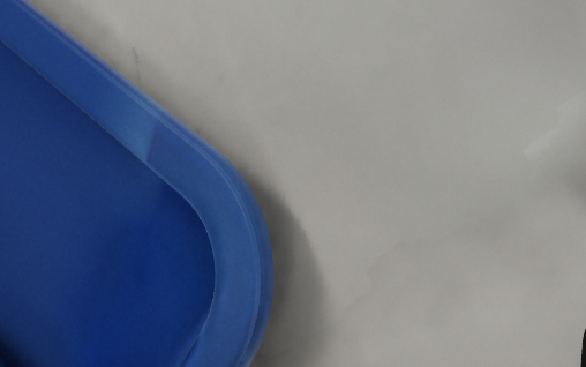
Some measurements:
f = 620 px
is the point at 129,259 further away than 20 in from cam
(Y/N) N
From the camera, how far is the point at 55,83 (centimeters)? 21.9
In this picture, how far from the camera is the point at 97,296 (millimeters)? 247
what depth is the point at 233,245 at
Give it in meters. 0.184
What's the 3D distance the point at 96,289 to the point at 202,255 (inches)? 2.1
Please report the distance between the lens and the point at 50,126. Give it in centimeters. 26.1
